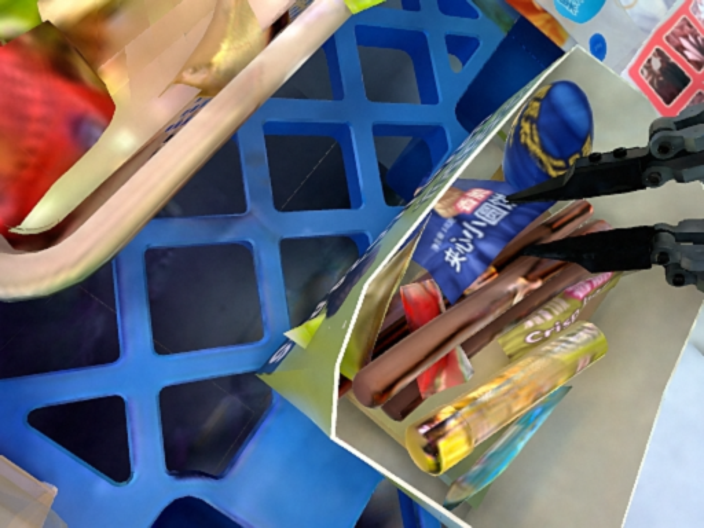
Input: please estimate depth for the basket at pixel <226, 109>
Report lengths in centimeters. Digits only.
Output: 19.5
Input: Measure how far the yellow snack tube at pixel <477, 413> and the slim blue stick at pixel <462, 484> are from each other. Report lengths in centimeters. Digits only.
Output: 3.9
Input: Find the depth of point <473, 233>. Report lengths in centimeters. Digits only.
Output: 27.3
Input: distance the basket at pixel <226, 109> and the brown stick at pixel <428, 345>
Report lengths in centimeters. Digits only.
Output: 12.7
